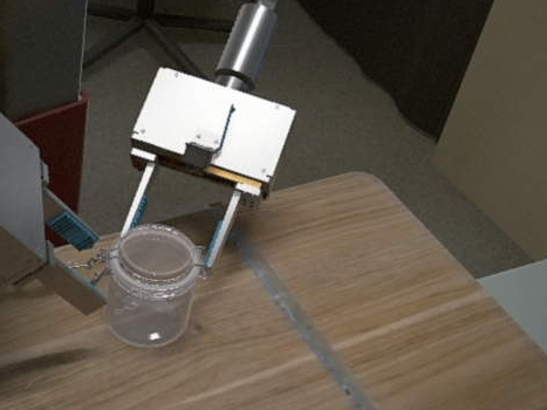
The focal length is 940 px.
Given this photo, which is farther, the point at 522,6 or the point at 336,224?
the point at 522,6

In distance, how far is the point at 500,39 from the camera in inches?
93.92

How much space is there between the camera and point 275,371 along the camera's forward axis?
86.6 centimetres

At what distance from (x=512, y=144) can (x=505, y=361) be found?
1.579 metres

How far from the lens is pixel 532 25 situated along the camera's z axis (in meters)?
2.293

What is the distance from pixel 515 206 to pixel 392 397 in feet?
5.565

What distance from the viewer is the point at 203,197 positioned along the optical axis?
238.6 cm

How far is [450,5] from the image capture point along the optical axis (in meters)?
2.566

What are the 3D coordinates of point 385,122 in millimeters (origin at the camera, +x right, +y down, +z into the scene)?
(337, -247, 2817)

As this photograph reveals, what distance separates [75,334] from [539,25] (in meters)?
1.734

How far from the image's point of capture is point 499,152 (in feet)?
8.129

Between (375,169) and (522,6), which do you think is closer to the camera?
(522,6)

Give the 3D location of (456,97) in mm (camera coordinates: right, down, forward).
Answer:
(498, -292, 2563)

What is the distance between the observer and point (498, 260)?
2.434 metres

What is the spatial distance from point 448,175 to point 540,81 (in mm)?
442

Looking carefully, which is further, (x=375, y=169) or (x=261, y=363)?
(x=375, y=169)

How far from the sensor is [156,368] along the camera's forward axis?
84.1 cm
